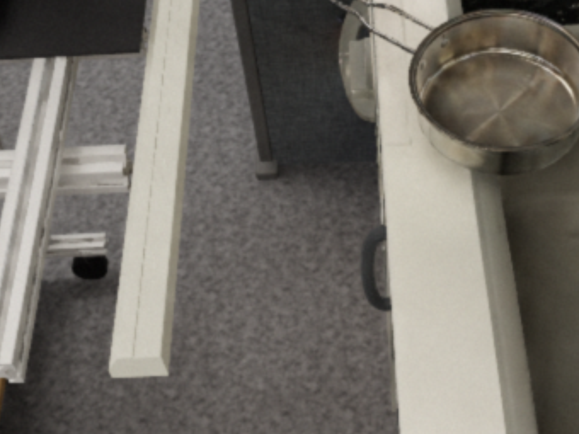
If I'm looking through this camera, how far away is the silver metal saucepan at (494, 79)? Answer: Judging by eye, the silver metal saucepan at (494, 79) is 22.0 in from the camera.
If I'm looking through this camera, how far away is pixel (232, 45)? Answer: Judging by eye, pixel (232, 45) is 58.6 in from the camera.
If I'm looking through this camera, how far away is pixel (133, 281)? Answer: Judging by eye, pixel (133, 281) is 20.1 in from the camera.
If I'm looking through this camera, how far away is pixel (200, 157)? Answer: Judging by eye, pixel (200, 157) is 54.2 in from the camera.
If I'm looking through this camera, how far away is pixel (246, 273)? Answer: Judging by eye, pixel (246, 273) is 49.9 in from the camera.
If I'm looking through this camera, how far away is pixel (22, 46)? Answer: Judging by eye, pixel (22, 46) is 23.8 in from the camera.
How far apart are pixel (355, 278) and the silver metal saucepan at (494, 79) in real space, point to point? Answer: Going straight from pixel (355, 278) to the silver metal saucepan at (494, 79) covers 27.8 in.
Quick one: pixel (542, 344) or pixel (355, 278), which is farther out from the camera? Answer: Depth comparison of pixel (355, 278) and pixel (542, 344): the farther is pixel (355, 278).
